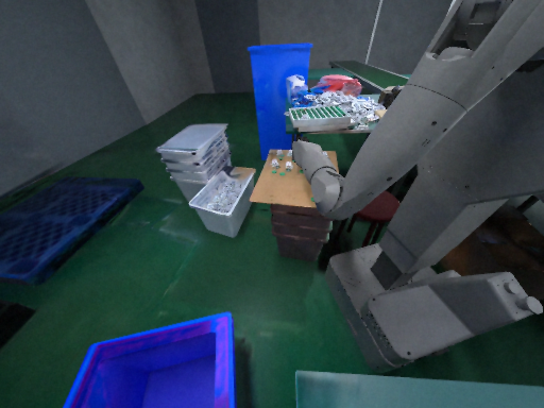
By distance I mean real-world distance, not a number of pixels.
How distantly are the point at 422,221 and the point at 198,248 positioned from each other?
1391 millimetres

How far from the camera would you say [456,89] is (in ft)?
0.929

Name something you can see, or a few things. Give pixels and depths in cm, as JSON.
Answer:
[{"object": "white tray", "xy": [345, 126], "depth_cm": 115.5}, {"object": "brown board", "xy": [277, 189], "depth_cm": 96.2}, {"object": "pink-red plastic bag", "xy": [334, 86], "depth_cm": 142.9}, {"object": "white plastic crate", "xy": [192, 163], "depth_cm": 143.4}]

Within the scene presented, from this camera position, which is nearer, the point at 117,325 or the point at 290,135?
the point at 117,325

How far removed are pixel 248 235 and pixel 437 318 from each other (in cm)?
117.3

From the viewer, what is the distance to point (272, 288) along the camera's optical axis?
1177mm

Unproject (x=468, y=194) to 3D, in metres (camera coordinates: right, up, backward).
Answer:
(0.506, 0.023, -0.469)

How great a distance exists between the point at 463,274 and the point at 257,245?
1268 mm

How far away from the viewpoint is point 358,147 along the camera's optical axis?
2583mm

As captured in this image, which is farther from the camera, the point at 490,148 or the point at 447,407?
the point at 490,148

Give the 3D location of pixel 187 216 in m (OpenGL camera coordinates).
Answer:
(-0.789, -0.114, -1.699)

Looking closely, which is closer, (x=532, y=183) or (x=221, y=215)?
(x=532, y=183)

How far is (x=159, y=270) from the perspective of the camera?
51.32 inches

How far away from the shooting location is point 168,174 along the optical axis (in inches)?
88.52

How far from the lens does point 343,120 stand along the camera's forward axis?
1.114 m

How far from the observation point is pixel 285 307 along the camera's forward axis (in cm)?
109.1

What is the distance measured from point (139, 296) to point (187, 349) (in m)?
0.631

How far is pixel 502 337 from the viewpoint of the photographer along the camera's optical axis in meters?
0.945
